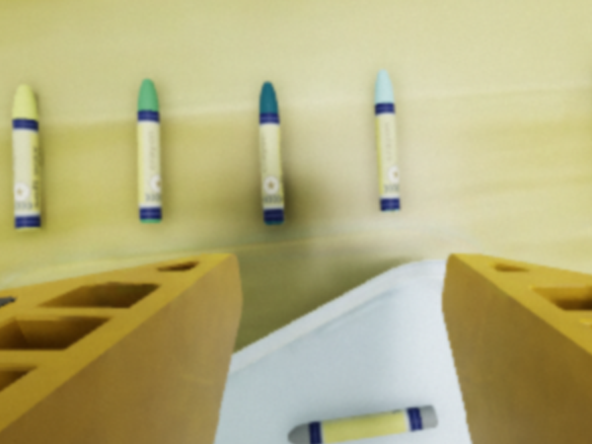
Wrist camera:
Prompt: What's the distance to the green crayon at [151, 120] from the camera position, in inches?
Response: 8.1 in

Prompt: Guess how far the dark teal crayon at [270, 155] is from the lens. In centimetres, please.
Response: 20.0 cm

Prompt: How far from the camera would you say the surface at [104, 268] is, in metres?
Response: 0.218 m

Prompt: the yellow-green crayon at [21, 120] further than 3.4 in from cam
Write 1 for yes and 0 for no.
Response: 1

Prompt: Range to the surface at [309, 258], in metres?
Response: 0.209 m

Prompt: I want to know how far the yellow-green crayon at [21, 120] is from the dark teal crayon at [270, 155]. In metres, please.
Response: 0.123 m

